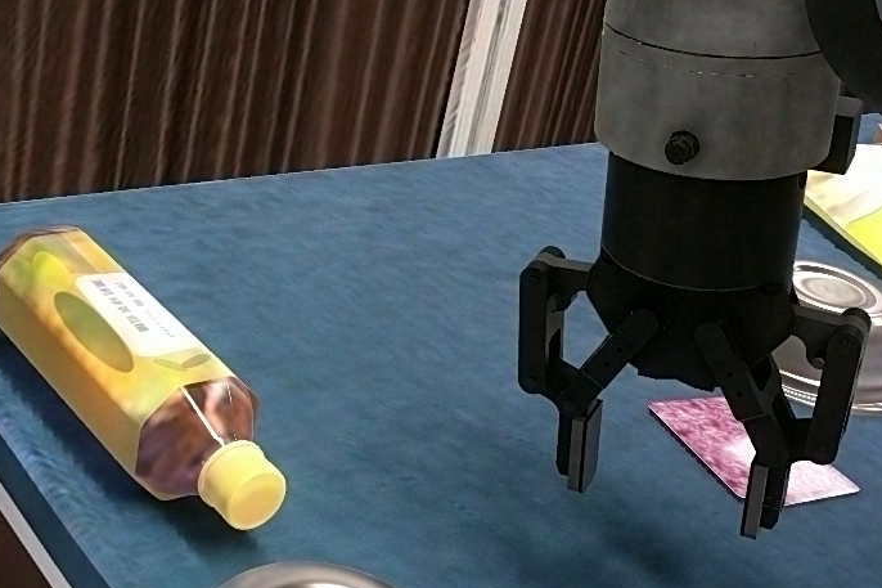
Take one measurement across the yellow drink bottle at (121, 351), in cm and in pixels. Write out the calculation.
True size ≈ 6.1 cm
Edges: (68, 405), (164, 308)
Size in the image = √((164 - 68)² + (405 - 308)²) = 136 px
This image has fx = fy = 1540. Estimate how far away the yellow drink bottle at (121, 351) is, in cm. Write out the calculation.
Distance = focal length · true size / size in the image = 1540 · 6.1 / 136 = 69.1 cm
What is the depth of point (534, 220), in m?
1.026
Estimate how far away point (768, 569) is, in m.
0.704
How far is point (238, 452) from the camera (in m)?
0.638
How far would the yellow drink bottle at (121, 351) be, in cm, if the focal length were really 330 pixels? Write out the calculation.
Distance = focal length · true size / size in the image = 330 · 6.1 / 136 = 14.8 cm
